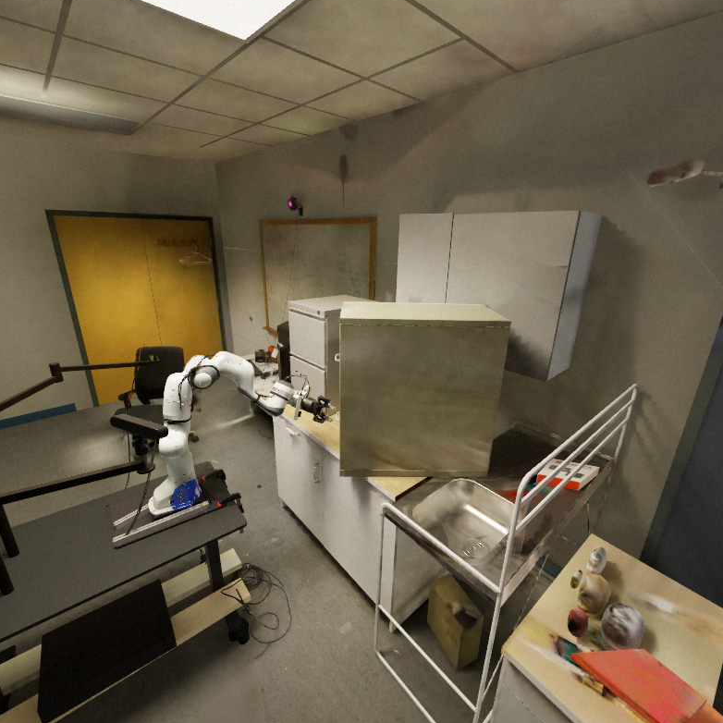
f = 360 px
Does the spot at column 286, row 335 sit beyond the 3.9 meters mark from the camera? Answer: No.
For the log: distance between the spot at column 131, row 643 and the carton near column 460, row 616? Answer in m. Answer: Around 1.51 meters.
What's the range from the camera to the spot at column 438, row 515? Answer in m. Answer: Around 1.68 meters.
In three-dimensional space, how far apart are the cabinet door near column 425, row 247 and the spot at column 443, row 412? Answer in m. Answer: Around 0.98 meters.
The carton near column 460, row 616 is it farther from camera than the cabinet door near column 425, row 247? Answer: No.
